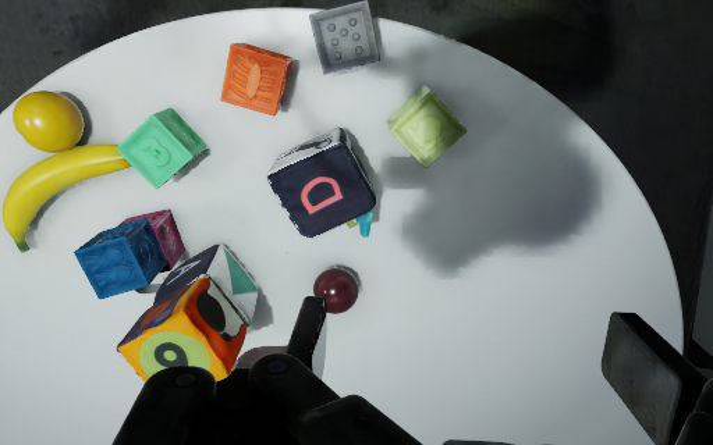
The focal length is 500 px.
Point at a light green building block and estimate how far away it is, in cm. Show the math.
Location: (419, 118)
Edge pixels: (403, 146), (446, 107)
Size in the image = √((446 - 403)² + (146 - 107)²) = 58 px
Real size ≈ 5.5 cm
Depth = focal length · real size / size in the image = 500 · 5.5 / 58 = 47.4 cm
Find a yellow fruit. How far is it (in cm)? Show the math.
Location: (52, 120)
Edge pixels: (26, 143), (69, 100)
Size in the image = √((69 - 26)² + (143 - 100)²) = 61 px
Real size ≈ 5.8 cm
Depth = focal length · real size / size in the image = 500 · 5.8 / 61 = 47.5 cm
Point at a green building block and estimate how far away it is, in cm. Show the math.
Location: (165, 155)
Edge pixels: (136, 170), (186, 123)
Size in the image = √((186 - 136)² + (170 - 123)²) = 69 px
Real size ≈ 7.3 cm
Depth = focal length · real size / size in the image = 500 · 7.3 / 69 = 52.9 cm
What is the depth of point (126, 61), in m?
0.51
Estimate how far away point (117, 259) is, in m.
0.47
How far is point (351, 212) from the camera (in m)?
0.49
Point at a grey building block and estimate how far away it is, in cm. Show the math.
Location: (334, 41)
Edge pixels: (338, 7), (353, 67)
Size in the image = √((353 - 338)² + (67 - 7)²) = 62 px
Real size ≈ 5.4 cm
Depth = focal length · real size / size in the image = 500 · 5.4 / 62 = 43.5 cm
